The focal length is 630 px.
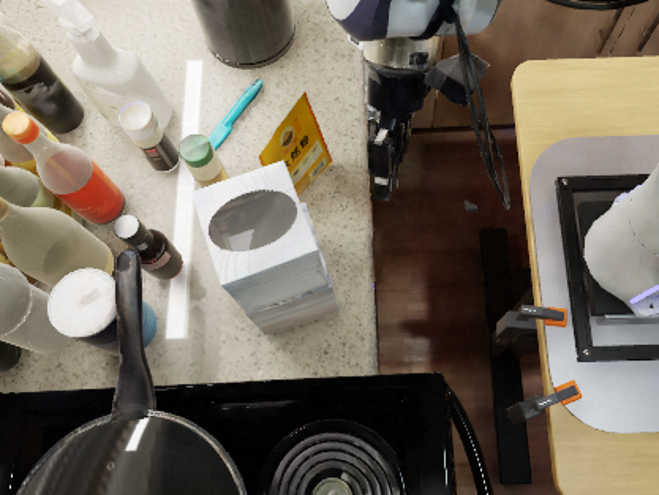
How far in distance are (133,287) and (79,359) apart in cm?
20.6

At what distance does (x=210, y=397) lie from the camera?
0.810 meters

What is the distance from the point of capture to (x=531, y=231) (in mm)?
978

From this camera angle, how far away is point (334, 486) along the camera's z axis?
765 millimetres

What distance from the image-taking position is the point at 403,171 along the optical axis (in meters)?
1.900

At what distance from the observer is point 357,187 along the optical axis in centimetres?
95.4

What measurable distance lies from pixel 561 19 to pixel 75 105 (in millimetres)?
1016

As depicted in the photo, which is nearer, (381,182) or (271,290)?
(271,290)

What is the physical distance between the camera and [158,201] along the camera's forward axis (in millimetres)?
972

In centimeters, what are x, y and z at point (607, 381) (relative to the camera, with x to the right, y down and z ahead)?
(40.3, 19.4, 88.4)

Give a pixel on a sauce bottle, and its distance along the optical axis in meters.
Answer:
(65, 179), 0.831 meters

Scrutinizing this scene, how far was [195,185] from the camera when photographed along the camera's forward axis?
97.6 cm

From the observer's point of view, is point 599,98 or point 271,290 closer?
point 271,290

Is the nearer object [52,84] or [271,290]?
[271,290]

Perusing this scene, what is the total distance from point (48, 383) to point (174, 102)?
1.506 feet

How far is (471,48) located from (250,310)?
986mm

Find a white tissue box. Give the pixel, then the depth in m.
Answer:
[253,231], 0.668 m

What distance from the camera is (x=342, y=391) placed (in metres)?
0.798

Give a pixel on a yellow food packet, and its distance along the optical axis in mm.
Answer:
(299, 149), 880 mm

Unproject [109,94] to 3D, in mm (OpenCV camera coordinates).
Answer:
(-306, -215, 911)
